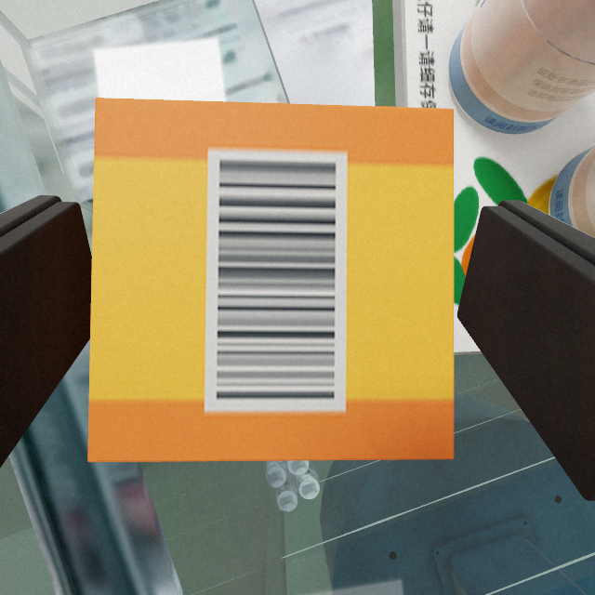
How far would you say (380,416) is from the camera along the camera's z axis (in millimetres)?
56

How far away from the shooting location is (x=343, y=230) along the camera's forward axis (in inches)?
2.21

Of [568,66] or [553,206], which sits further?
[553,206]

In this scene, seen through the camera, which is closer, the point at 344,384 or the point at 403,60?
the point at 344,384

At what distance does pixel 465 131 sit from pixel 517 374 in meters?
0.099

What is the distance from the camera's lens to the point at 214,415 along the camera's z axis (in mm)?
55

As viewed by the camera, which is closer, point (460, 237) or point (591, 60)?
point (591, 60)

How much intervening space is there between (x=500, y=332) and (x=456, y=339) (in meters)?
0.069

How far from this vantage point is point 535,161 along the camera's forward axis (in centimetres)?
13.5

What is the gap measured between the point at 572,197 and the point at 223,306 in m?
0.115

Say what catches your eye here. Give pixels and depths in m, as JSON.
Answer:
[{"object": "pill bottle", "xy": [512, 70], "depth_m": 0.107}, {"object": "orange medicine box", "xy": [333, 224], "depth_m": 0.056}]

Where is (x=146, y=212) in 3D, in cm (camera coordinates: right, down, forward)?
(-1.9, -1.1, 5.5)

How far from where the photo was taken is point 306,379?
2.18 inches

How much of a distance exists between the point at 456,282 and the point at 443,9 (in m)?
0.087

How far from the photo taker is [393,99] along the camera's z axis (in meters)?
0.150

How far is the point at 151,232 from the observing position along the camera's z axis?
0.055 m

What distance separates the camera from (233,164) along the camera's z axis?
56mm

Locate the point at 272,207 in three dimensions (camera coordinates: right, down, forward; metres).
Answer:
(-0.003, -0.012, 0.056)
